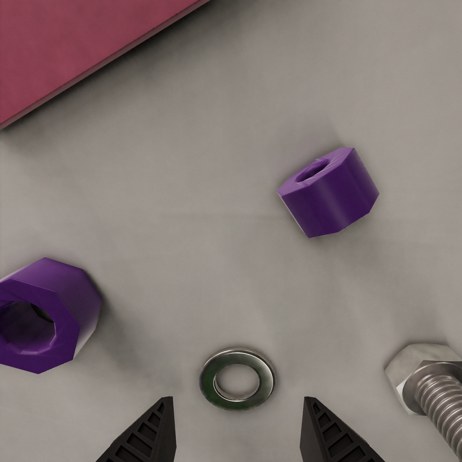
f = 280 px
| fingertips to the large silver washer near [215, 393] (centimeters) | 2.1 |
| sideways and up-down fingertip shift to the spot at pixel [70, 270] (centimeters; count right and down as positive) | -6.9, -5.8 |
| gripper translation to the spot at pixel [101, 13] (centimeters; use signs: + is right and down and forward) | -4.3, -14.7, 1.3 |
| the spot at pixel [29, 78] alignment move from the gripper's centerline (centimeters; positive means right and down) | -6.9, -12.9 |
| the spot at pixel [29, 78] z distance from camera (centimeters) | 9.3 |
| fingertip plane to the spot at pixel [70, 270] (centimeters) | 1.6 |
